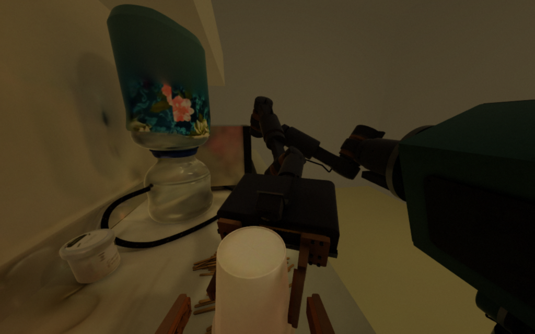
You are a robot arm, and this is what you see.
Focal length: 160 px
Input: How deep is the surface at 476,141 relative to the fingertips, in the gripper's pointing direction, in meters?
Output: 0.126 meters
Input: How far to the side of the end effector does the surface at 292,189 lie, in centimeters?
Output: 4.3 centimeters right
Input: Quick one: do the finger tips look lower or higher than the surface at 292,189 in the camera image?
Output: lower
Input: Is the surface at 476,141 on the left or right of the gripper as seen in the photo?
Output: right
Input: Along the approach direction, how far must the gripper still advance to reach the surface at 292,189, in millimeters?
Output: 119 millimeters
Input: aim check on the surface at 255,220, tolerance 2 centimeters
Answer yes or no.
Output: yes
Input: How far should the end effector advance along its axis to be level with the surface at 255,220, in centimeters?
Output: 9.0 centimeters
